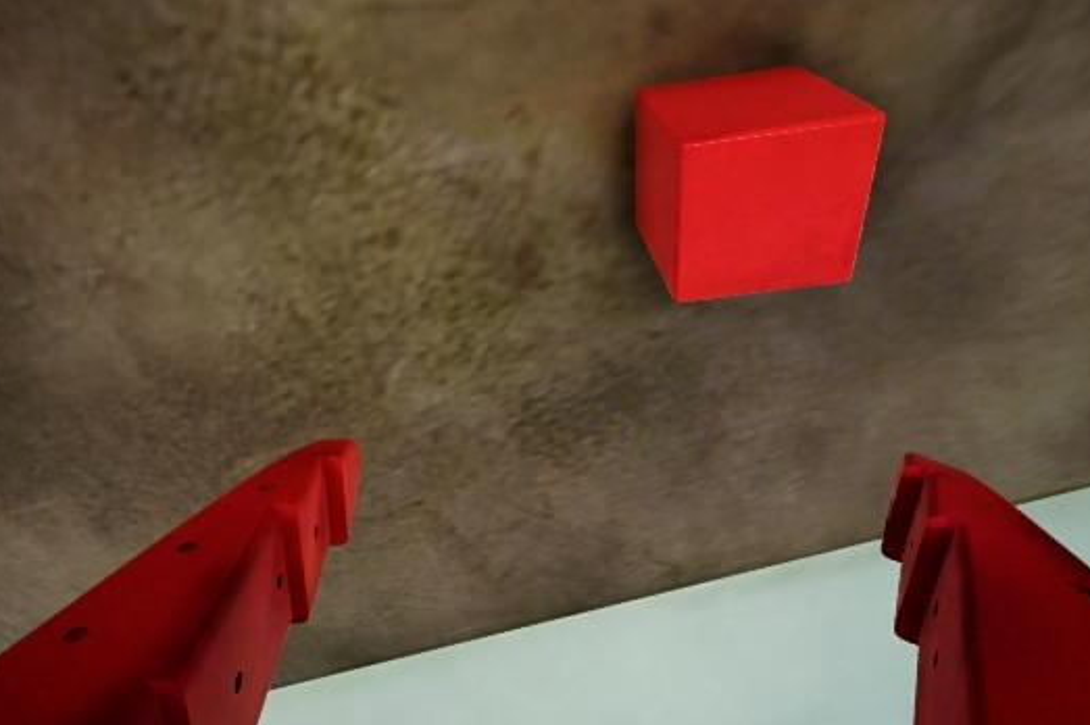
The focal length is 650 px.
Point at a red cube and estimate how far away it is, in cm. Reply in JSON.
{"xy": [793, 146], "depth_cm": 11.9}
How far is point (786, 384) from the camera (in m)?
0.203
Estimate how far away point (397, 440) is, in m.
0.212
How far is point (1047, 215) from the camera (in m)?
0.172
